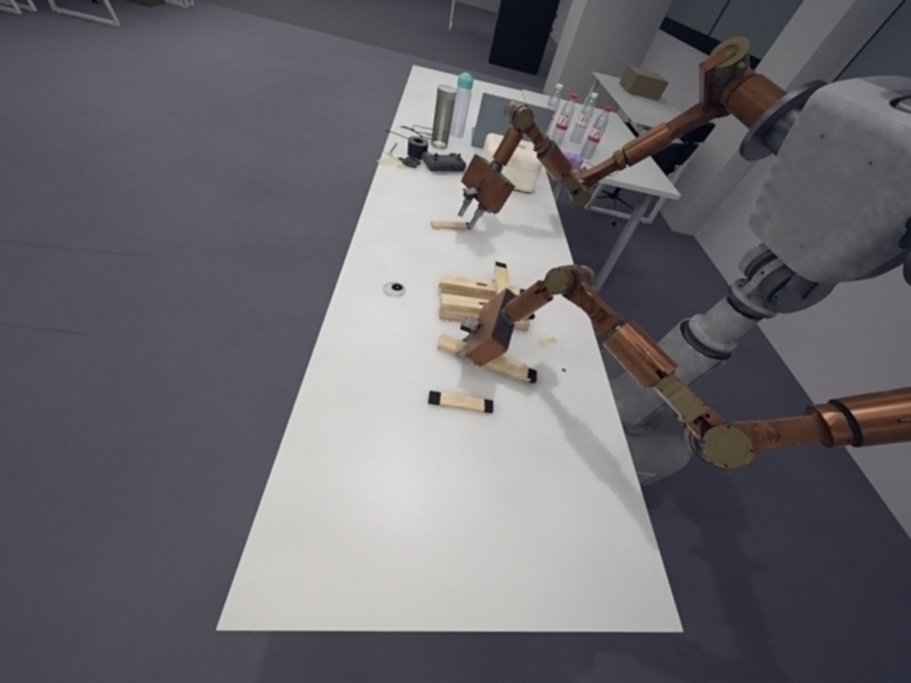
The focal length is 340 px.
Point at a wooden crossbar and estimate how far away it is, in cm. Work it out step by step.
Location: (447, 397)
Edges: (428, 396), (493, 407)
Span in pixels = sqrt((493 - 428)^2 + (407 - 396)^2) = 66 px
Physical span ≈ 13.8 cm
Distance from the camera = focal length * physical span / span in pixels = 340 * 13.8 / 66 = 71.1 cm
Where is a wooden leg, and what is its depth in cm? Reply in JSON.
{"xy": [510, 369], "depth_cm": 76.3}
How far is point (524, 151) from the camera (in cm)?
127.5
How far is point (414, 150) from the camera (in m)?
1.34
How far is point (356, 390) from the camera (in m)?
0.68
